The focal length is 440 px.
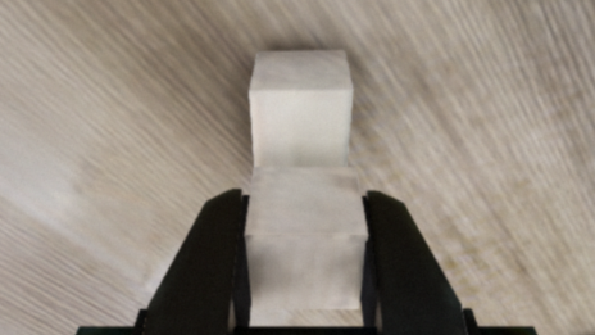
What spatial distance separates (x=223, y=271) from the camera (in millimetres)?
100

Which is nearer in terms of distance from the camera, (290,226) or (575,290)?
(290,226)

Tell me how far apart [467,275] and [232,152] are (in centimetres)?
13.4

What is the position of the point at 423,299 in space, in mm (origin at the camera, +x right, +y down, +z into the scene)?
(27, 28, 94)

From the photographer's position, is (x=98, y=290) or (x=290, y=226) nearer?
(x=290, y=226)

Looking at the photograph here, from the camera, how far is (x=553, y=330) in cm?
24.9

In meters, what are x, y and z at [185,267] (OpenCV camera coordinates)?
(-0.026, 0.023, 0.101)

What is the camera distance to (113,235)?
20.4cm

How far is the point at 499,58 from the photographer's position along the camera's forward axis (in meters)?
0.150

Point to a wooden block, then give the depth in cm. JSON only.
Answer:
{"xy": [296, 216], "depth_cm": 11.2}

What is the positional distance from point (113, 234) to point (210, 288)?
12.7 centimetres

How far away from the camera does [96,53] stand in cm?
15.0

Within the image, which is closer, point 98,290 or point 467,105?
point 467,105

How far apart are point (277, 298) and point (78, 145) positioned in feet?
0.347

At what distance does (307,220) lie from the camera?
11.1 cm

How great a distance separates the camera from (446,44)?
0.147 m

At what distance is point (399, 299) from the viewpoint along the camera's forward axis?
9.4 centimetres

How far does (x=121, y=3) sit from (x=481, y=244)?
0.594 ft
